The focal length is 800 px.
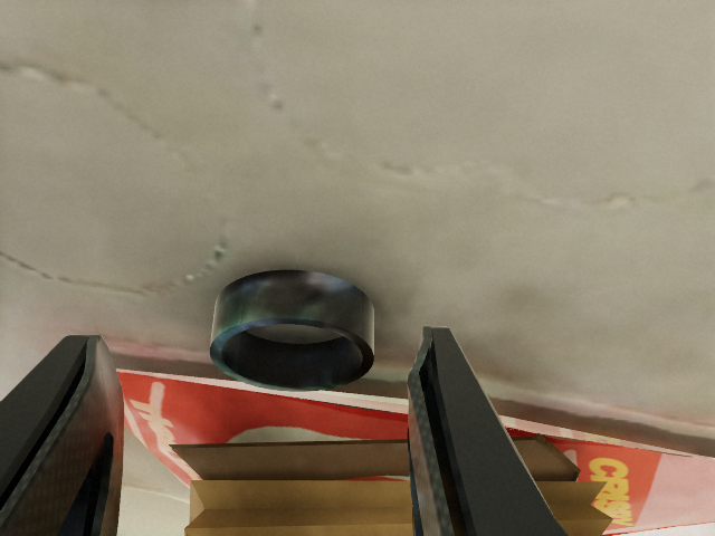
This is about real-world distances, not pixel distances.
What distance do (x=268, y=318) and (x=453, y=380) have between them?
0.024 m

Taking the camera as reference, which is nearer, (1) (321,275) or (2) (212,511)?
(1) (321,275)

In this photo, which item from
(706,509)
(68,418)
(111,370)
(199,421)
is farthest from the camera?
(706,509)

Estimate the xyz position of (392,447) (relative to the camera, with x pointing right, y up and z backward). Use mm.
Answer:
(5, -25, -113)

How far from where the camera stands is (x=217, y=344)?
10.3 cm

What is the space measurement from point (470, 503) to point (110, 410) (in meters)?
0.047

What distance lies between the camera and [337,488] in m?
0.125

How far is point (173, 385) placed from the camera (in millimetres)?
118

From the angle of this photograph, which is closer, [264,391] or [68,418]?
[68,418]

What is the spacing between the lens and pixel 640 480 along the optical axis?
5.54 inches

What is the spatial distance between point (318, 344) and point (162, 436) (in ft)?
0.112

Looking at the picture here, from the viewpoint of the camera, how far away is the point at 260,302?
9.9 cm

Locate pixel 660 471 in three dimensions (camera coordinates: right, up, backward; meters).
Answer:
(0.053, -0.036, -0.140)

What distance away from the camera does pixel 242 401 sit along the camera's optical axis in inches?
4.70

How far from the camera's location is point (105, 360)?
0.324 ft

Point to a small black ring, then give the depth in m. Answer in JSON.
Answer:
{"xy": [286, 370], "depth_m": 0.115}

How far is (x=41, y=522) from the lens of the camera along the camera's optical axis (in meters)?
0.074
